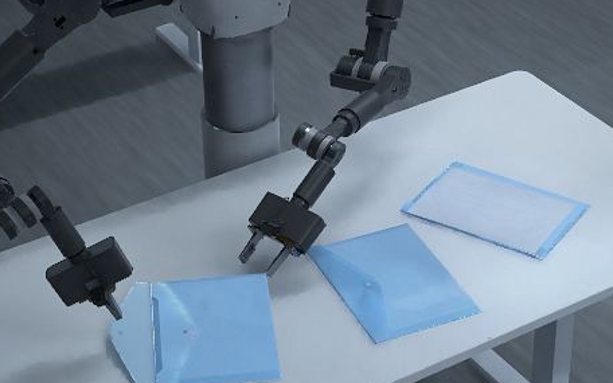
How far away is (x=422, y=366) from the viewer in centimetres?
319.5

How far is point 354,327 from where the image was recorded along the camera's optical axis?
329.7 centimetres

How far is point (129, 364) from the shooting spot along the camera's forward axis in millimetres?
3198

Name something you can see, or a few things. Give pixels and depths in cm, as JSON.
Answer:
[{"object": "light blue document pouch", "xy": [215, 336], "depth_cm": 327.7}]

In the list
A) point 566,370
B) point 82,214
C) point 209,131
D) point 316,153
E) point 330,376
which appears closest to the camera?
point 330,376

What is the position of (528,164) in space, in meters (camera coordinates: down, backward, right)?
(-0.060, -3.765, 0.499)

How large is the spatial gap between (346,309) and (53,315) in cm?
58.5

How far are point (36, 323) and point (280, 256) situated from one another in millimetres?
501

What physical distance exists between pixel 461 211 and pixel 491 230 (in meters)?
0.090

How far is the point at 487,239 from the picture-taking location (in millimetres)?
3520

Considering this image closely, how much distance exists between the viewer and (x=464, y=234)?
3548mm

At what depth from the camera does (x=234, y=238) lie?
3554 millimetres

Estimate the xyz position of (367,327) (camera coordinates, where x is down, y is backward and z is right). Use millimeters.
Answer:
(266, -3284, 120)

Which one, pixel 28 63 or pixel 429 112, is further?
pixel 429 112

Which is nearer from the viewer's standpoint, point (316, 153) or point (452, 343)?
point (452, 343)

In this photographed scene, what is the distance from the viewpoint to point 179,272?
3.459m

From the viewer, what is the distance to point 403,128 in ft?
12.807

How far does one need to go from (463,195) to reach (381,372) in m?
0.612
